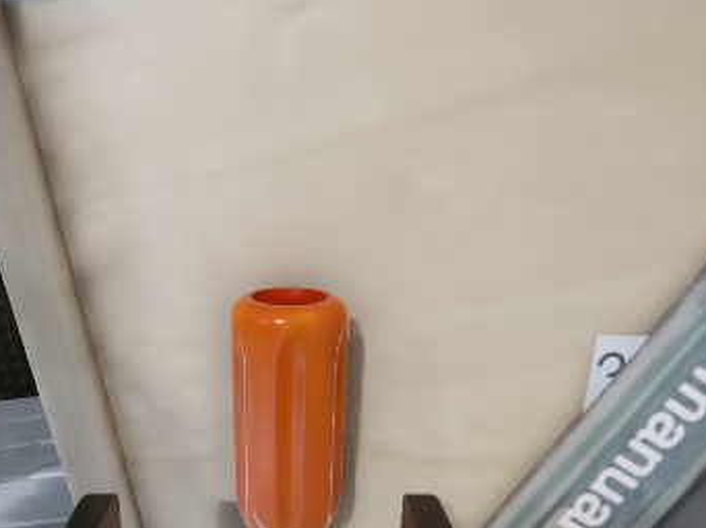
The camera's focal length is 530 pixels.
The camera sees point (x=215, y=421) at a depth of 6 in.
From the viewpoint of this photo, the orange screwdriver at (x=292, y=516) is 5 in away.
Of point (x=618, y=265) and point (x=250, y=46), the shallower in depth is point (x=250, y=46).
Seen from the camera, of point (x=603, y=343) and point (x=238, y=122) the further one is point (x=603, y=343).
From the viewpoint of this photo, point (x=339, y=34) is 6 in away.
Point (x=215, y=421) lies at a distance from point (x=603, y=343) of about 5 in.
